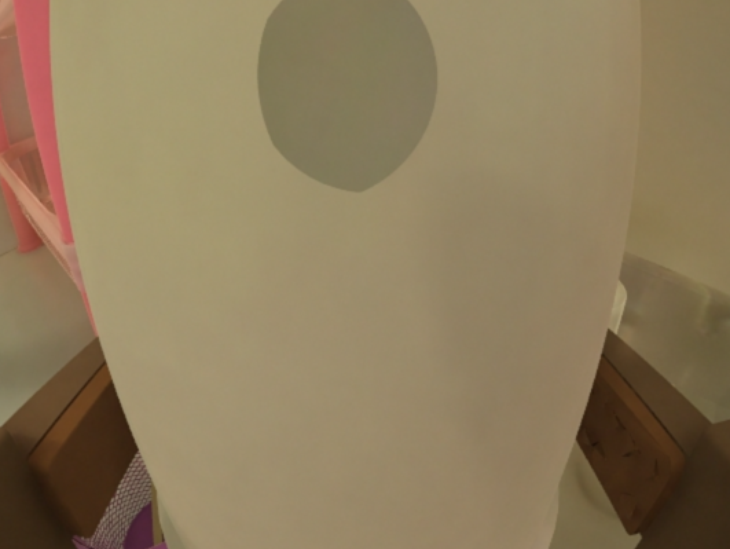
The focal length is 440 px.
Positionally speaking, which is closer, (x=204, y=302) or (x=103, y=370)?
(x=204, y=302)

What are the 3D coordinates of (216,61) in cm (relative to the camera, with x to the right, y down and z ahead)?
(-0.6, -0.9, 1.6)

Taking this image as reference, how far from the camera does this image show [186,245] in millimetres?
20

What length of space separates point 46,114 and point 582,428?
243 mm

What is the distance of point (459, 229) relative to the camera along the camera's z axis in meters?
0.019

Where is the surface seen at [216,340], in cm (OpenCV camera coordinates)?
(-0.8, 0.3, 2.2)

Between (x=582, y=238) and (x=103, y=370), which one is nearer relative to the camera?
(x=582, y=238)

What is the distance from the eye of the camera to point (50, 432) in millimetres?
36

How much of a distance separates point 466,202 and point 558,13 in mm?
10

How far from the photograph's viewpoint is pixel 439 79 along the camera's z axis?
0.053ft

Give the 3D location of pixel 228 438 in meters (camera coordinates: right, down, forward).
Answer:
(-0.008, 0.010, 0.025)

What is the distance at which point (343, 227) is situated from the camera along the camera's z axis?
18 mm

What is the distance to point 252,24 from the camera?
15 millimetres

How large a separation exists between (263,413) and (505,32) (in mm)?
23

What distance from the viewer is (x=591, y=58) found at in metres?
0.018

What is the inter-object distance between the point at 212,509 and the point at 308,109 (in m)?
0.057

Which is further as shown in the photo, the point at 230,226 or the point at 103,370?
the point at 103,370

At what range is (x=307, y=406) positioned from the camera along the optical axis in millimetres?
23

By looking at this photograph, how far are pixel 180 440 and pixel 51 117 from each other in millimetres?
222

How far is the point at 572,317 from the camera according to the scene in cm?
2.5

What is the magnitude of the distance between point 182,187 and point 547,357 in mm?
22
